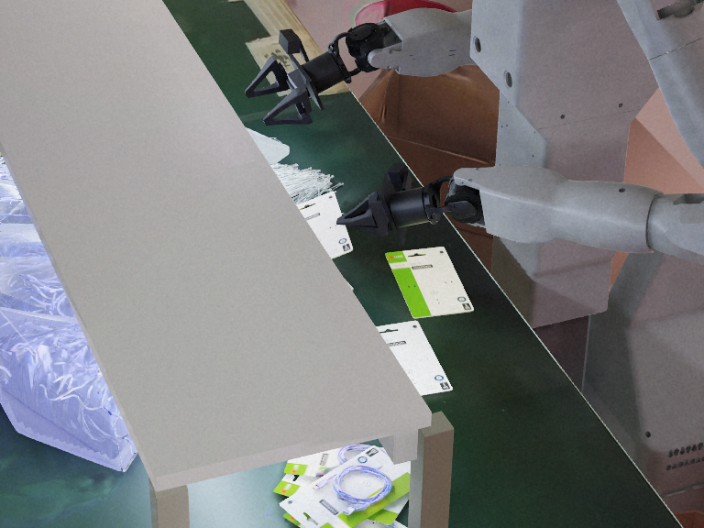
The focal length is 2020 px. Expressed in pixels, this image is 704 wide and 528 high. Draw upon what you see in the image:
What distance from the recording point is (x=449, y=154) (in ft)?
13.436

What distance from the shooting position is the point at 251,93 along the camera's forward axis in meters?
3.459

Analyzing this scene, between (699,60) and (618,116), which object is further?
(618,116)

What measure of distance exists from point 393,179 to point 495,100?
3.631 feet

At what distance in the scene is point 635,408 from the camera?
357.8cm

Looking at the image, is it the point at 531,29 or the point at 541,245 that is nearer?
the point at 531,29

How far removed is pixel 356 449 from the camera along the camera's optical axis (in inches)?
114.63

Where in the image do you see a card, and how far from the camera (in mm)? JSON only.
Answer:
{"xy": [420, 274], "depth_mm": 3287}

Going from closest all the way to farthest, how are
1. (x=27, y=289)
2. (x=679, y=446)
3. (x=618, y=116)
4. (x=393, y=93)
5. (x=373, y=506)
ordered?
(x=373, y=506)
(x=27, y=289)
(x=618, y=116)
(x=679, y=446)
(x=393, y=93)

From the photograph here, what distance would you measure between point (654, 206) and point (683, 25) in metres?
0.286

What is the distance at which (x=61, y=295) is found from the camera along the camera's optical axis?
301.3cm

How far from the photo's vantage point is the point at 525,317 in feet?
11.443

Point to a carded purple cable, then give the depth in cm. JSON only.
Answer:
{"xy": [324, 505], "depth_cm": 279.8}

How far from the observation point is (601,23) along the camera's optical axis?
316.5cm

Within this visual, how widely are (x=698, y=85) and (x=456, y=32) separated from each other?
62.5 centimetres

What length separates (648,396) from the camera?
358.5 cm

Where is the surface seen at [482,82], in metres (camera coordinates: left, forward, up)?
(-0.282, 4.357, 0.393)

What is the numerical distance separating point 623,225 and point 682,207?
9.4cm

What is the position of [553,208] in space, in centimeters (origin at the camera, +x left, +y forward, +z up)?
(-30.9, 309.7, 8.5)
